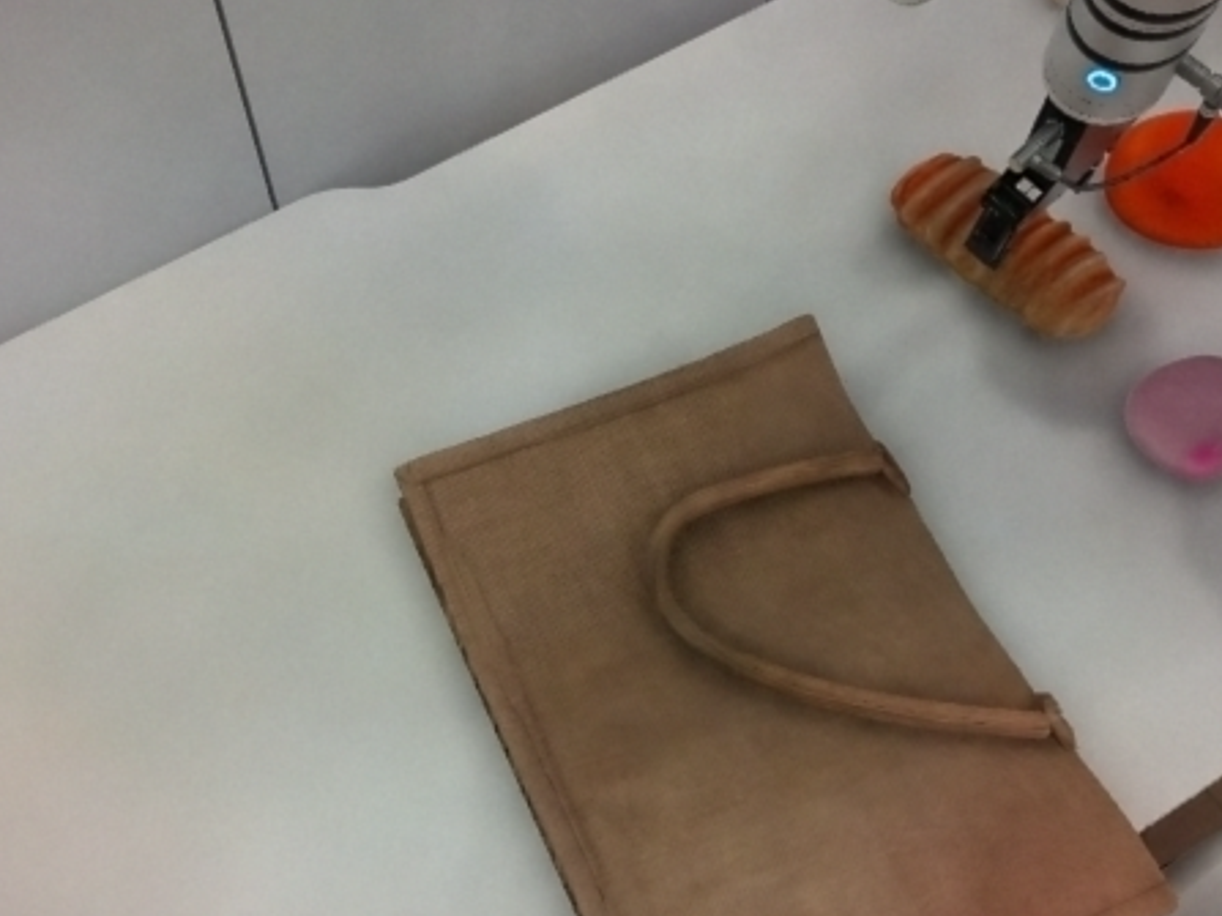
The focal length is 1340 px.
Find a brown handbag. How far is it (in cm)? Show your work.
Location: (794, 780)
Edge pixels: (527, 805), (975, 608)
Span in pixels = √((975 − 527)² + (805 − 608)²) = 489 px
Real span ≈ 25.6 cm
Depth = focal length × real span / span in pixels = 1340 × 25.6 / 489 = 70.2 cm
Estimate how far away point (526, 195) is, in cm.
86.4
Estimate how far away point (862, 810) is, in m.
0.653
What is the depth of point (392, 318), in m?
0.828
